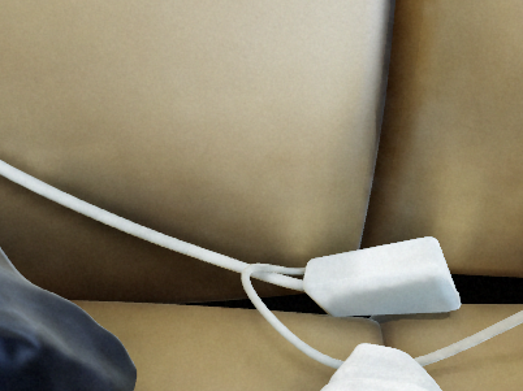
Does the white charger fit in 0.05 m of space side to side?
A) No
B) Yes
B
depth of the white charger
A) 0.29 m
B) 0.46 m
A
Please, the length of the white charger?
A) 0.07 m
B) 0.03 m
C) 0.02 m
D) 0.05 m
A
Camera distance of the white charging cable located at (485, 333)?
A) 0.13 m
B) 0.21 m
B
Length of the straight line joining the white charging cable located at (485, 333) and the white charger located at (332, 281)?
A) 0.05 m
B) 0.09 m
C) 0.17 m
B
